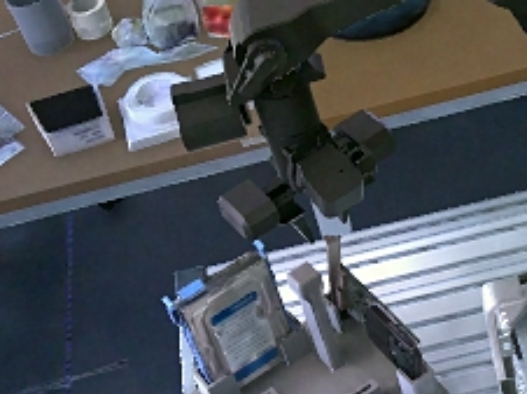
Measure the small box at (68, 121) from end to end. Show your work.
True span ≈ 10.0 cm
Endpoints: (39, 130), (104, 111)
Span in pixels = √((104 − 39)² + (130 − 111)²) = 68 px
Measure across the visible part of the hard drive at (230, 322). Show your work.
True span ≈ 11.1 cm
Endpoints: (189, 346), (279, 296)
Span in pixels = √((279 − 189)² + (346 − 296)²) = 103 px
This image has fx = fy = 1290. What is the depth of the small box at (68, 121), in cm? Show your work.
Distance = focal length × true span / span in pixels = 1290 × 10.0 / 68 = 189.7 cm
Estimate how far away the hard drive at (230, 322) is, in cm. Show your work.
Distance = focal length × true span / span in pixels = 1290 × 11.1 / 103 = 139.0 cm
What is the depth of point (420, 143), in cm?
299.5
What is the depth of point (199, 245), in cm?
289.2
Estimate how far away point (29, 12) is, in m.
2.04
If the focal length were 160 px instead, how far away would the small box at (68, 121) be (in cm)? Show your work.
Distance = focal length × true span / span in pixels = 160 × 10.0 / 68 = 23.5 cm
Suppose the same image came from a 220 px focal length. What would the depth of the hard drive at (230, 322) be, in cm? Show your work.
Distance = focal length × true span / span in pixels = 220 × 11.1 / 103 = 23.7 cm
